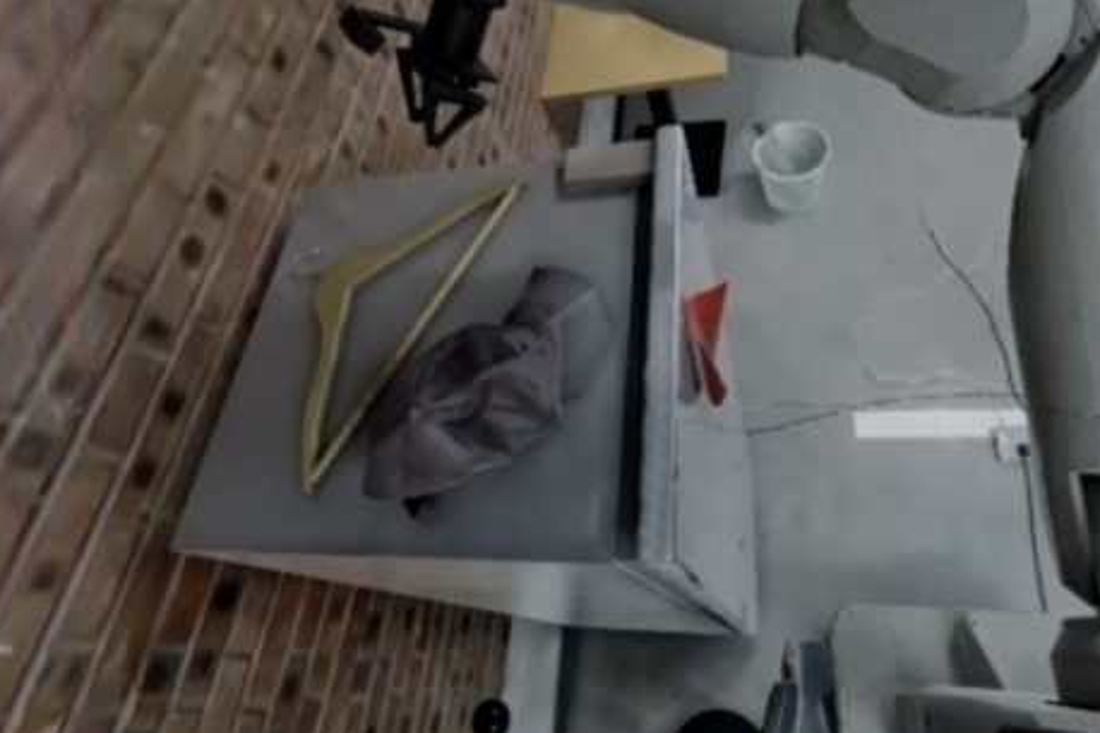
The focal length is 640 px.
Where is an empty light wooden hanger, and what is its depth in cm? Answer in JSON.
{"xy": [332, 313], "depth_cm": 77.4}
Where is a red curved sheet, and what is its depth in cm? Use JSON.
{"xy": [709, 318], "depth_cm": 79.4}
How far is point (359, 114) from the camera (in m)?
1.16
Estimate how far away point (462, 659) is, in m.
1.42
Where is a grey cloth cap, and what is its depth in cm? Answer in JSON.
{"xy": [474, 388], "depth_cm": 57.1}
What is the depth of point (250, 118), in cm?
92.0
